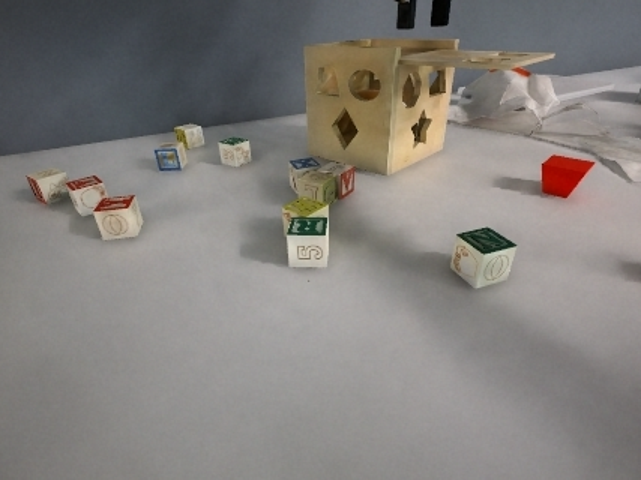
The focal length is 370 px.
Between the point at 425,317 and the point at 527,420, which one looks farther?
the point at 425,317

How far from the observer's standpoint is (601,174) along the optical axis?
446 mm

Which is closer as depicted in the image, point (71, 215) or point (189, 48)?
point (71, 215)

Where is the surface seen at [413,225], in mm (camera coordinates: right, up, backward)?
(88, 14, -350)

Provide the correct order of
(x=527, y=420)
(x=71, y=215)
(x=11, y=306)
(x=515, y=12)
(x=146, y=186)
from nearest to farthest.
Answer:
(x=527, y=420)
(x=11, y=306)
(x=71, y=215)
(x=146, y=186)
(x=515, y=12)

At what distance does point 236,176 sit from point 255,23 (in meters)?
0.354

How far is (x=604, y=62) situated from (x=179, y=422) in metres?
1.484

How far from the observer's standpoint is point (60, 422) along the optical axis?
184mm

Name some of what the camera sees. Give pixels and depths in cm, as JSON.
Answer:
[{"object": "green letter block", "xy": [300, 236], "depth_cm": 27.9}, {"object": "wooden shape sorter cube", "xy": [385, 59], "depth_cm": 39.6}, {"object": "crumpled white bag", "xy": [500, 107], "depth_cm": 61.9}]

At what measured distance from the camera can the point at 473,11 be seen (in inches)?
33.33

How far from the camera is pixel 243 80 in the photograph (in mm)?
686

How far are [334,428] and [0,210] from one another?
44.0 cm

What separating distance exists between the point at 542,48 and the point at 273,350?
3.781 ft

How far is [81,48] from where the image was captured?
1.829 feet

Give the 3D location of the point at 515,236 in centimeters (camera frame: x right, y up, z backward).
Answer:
(17.3, 0.3, -32.9)

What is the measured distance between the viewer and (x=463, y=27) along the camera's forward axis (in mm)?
854

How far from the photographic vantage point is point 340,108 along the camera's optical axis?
46.6 centimetres

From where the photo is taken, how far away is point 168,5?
583 millimetres
